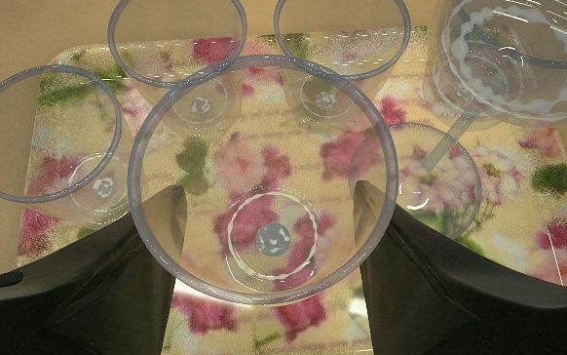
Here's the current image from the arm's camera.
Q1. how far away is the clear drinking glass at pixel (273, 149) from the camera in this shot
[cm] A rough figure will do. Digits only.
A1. 15

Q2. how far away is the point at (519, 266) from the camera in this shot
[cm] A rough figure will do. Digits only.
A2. 23

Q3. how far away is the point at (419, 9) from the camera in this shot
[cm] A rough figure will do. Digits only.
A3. 30

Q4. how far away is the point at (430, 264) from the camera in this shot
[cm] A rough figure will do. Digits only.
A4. 8

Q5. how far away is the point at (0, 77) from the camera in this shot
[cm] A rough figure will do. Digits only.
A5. 28

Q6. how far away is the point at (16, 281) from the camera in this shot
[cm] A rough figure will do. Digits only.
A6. 7

